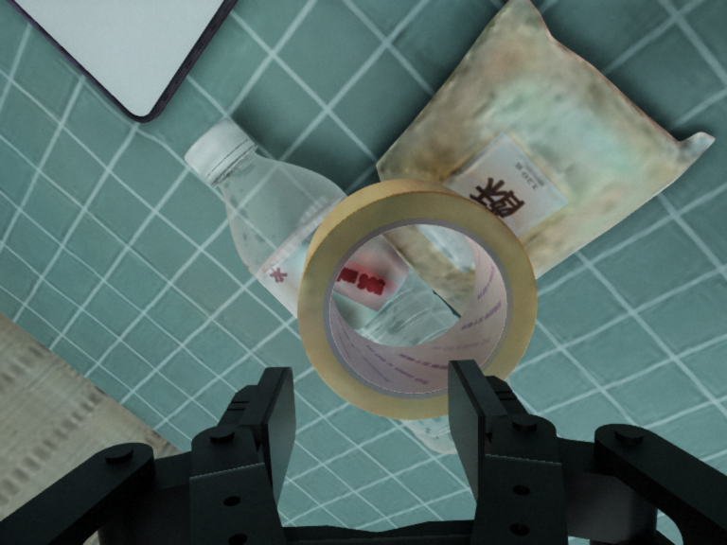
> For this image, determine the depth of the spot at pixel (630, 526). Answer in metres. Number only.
0.101
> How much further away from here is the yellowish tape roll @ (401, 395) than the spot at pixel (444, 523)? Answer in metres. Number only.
0.143
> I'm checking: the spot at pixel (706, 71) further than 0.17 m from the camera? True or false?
true
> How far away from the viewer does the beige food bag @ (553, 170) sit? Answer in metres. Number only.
0.238
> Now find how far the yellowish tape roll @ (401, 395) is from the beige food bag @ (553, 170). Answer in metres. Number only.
0.118
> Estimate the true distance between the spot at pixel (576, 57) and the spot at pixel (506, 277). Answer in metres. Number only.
0.096
